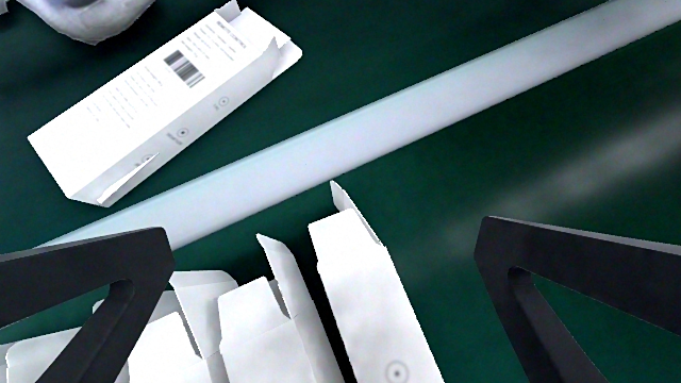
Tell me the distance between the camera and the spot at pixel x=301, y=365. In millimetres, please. ~96 millimeters
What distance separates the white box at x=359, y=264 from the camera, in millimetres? ~105 millimeters
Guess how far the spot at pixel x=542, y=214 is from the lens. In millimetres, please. ~170 millimeters
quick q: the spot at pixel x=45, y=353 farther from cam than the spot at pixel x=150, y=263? yes
